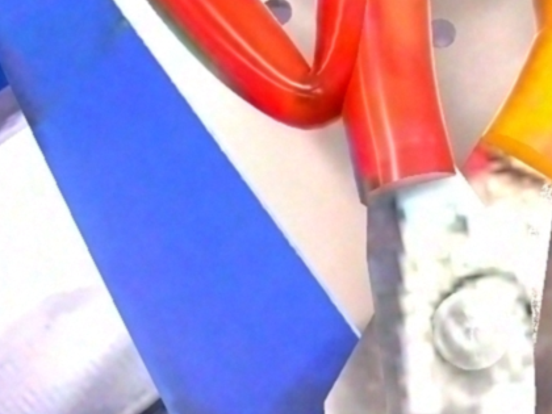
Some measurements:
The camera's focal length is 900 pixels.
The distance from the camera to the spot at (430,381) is 10.0cm.
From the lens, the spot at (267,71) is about 10.8cm away.
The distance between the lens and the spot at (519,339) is 10.0cm.
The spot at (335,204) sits 17.4cm from the camera.
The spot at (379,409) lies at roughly 10.2cm from the camera.
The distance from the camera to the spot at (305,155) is 17.7cm.
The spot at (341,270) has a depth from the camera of 17.1cm.
